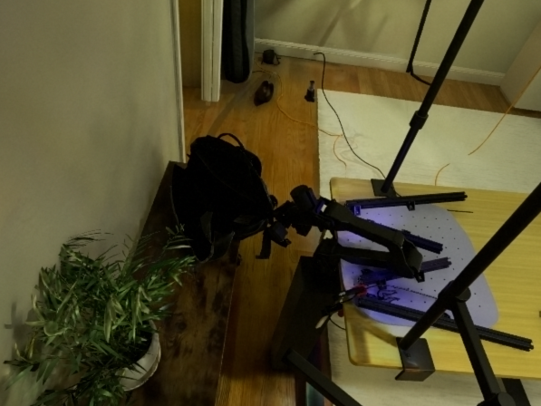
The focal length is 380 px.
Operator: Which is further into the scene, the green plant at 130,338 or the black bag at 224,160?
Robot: The black bag is further away.
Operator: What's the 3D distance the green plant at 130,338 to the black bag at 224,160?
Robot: Straight line: 61.3 centimetres.
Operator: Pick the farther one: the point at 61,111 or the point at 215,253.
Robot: I think the point at 215,253.
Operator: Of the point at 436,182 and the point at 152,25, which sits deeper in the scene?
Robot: The point at 436,182 is deeper.
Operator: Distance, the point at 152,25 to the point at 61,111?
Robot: approx 63.1 centimetres
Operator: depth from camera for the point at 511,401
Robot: Roughly 68.3 centimetres.
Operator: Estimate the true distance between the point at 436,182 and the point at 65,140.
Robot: That's roughly 267.6 centimetres.
